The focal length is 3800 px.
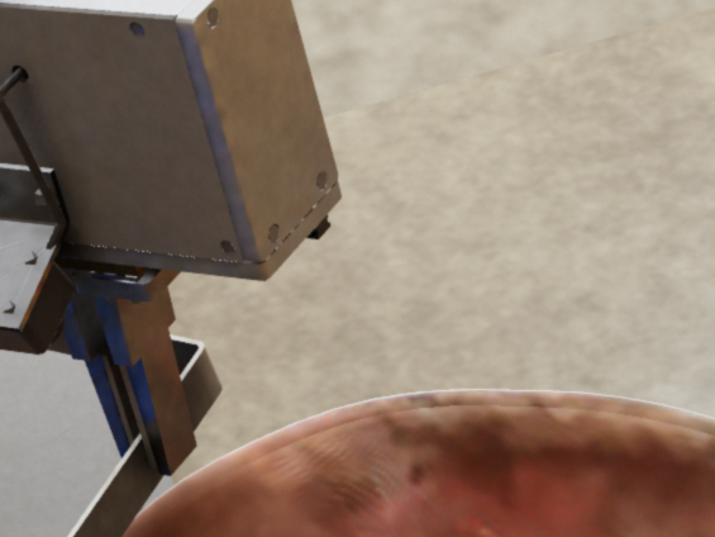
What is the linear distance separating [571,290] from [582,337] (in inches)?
1.29

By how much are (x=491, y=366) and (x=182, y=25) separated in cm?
99.9

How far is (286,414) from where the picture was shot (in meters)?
1.959

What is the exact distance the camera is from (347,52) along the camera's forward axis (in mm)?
2128

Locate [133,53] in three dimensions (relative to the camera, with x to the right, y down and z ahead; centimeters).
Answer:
(-5.9, -5.7, 100.7)

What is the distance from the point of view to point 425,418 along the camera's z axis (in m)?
1.274

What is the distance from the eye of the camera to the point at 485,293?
6.597 ft

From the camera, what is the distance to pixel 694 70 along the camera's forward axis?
6.941 feet

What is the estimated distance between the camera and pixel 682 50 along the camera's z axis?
2.126 metres

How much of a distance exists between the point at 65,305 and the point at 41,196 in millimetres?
33

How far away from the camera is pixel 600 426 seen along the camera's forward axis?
128.1 cm

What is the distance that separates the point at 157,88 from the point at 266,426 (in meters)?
0.953

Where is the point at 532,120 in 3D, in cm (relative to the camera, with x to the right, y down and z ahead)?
(9.6, -8.1, 209.2)

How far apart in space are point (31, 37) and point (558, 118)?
3.572ft

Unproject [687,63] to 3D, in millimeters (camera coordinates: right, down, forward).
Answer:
(184, -114, 2119)

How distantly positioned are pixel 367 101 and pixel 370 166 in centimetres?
4.8

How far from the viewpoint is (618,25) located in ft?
7.017

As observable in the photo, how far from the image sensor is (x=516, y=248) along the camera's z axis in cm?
203.1
